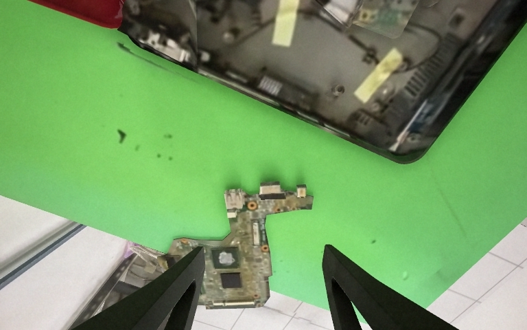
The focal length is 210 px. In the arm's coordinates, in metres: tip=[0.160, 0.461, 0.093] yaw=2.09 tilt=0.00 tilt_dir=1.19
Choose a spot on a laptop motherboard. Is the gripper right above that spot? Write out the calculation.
Laptop motherboard: at (248, 244)
Where the gripper would land: (264, 197)
Gap right in the image ≈ -0.013 m
Gap up in the image ≈ -0.045 m
Image right, in the arm's axes = (cos(yaw), sin(yaw)) = (cos(2.09), sin(2.09)) = (-0.496, 0.868)
Image up, in the arm's axes = (-sin(yaw), cos(yaw)) = (-0.868, -0.496)
Move = gap right × image right + gap up × image up = -0.013 × (-0.496, 0.868) + (-0.045) × (-0.868, -0.496) = (0.046, 0.011) m
Target = tip + move = (0.160, 0.461) + (0.046, 0.011) = (0.206, 0.472) m
Distance to move = √(0.046² + 0.011²) = 0.047 m
Lined up (within 0.02 m)? 0.047 ≥ 0.02, so no
